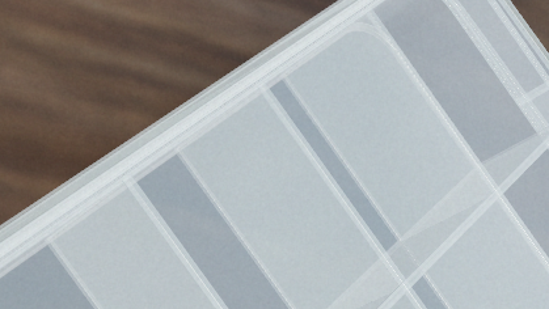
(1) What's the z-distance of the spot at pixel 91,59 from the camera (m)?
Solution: About 0.162m
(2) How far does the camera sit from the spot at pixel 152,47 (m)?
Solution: About 0.169m
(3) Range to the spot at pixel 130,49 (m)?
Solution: About 0.167m
